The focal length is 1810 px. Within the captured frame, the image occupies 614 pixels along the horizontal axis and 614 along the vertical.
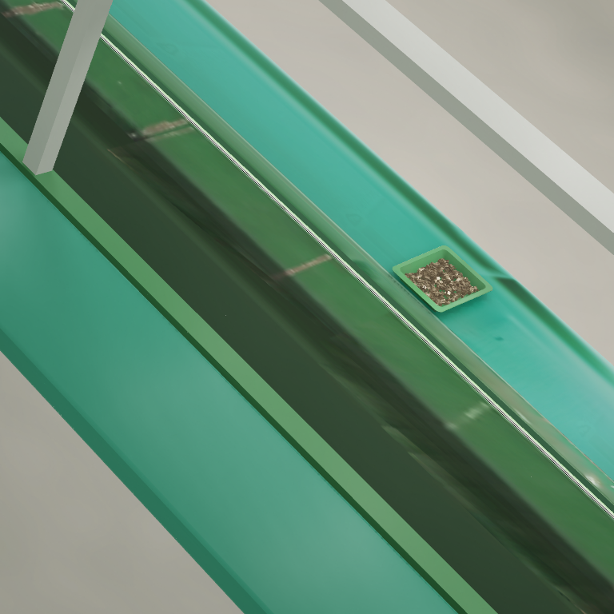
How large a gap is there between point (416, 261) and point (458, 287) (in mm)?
97

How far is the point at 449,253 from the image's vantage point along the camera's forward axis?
359.6cm

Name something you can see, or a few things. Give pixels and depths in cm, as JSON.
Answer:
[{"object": "green tray", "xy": [408, 268], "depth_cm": 351.7}]

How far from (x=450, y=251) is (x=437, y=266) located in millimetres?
59

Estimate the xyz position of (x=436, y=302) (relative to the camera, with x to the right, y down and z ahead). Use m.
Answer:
(0.248, -0.008, 3.469)

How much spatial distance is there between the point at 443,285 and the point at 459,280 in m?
0.05

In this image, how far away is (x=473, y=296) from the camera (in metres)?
3.52

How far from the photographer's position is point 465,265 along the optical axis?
11.754ft

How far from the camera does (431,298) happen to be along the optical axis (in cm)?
347.5

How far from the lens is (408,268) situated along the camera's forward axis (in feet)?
11.54

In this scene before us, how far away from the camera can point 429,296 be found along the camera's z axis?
347.5cm

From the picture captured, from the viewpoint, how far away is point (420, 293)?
3.46 metres

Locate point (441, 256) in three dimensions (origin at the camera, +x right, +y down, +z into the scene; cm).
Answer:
(26.8, -10.1, 359.7)

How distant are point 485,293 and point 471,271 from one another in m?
0.06

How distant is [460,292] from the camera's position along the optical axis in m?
3.53
